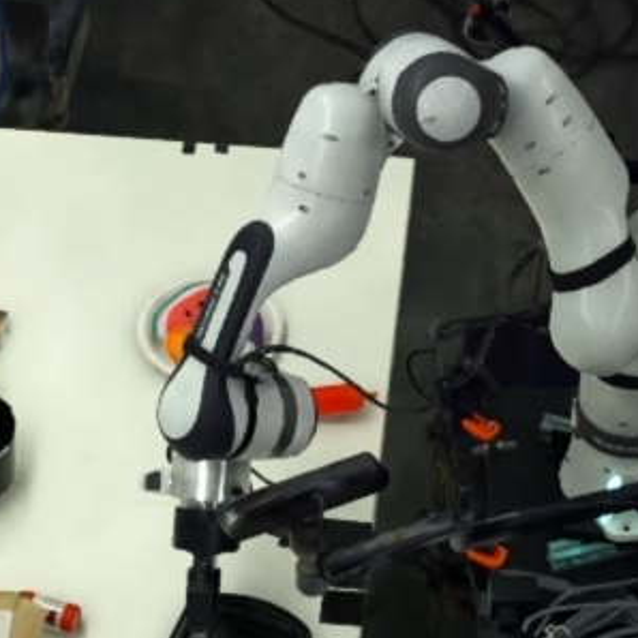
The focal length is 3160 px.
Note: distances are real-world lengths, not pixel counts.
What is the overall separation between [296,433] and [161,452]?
42.8cm

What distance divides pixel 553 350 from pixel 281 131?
1.429 m

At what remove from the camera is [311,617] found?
3.611m

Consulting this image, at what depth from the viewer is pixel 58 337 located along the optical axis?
3898 mm

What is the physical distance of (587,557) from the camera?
3.660 meters

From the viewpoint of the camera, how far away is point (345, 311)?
3.929m

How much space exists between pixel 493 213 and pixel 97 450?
4.869 feet

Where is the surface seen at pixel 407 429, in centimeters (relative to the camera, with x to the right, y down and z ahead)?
(13.5, 16.8, 480.8)

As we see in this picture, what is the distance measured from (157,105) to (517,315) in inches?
58.30

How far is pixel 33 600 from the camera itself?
3.585 metres

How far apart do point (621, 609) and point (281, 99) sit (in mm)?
1879

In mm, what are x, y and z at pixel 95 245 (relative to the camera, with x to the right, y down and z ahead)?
(-284, -94, 4004)

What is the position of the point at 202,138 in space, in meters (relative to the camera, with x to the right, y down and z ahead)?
(-0.194, -0.300, 5.230)

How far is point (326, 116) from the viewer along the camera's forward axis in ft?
10.806

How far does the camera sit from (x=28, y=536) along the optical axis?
3.689 metres

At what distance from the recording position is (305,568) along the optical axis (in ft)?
10.398

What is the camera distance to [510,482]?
12.282ft
